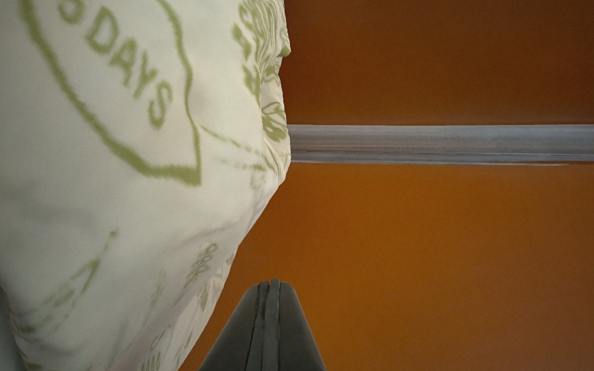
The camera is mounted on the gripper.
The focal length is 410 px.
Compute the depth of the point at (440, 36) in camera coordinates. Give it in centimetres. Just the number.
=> 47.3
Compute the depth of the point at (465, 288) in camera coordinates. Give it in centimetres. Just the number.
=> 43.6
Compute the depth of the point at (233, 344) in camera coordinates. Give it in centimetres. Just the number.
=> 6.4
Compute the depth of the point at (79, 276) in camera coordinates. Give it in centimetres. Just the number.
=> 7.0
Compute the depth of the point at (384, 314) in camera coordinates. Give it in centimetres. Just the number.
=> 42.4
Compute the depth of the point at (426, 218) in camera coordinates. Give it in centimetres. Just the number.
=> 50.6
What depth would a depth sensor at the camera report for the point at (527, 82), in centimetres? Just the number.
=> 50.5
